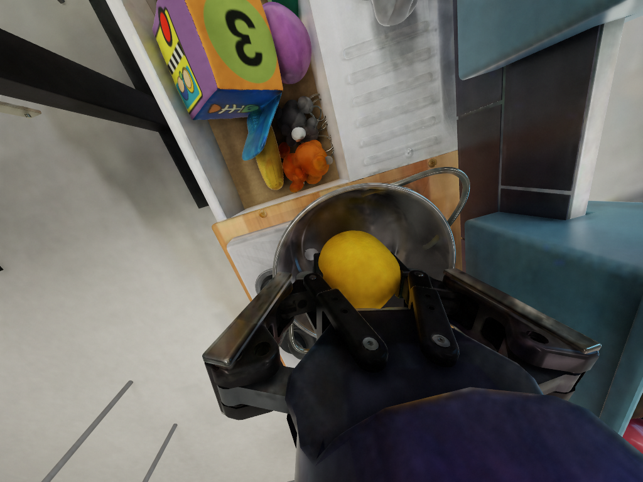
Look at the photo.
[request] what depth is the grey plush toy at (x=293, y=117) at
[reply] 9.5 inches.
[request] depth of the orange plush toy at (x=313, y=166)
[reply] 9.4 inches.
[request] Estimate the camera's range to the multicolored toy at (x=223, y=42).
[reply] 6.3 inches.
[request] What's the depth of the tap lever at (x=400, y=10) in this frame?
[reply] 4.8 inches.
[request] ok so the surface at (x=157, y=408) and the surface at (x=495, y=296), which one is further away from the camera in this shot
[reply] The surface at (x=157, y=408).
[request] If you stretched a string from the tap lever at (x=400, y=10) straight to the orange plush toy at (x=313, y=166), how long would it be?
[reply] 5.6 inches.
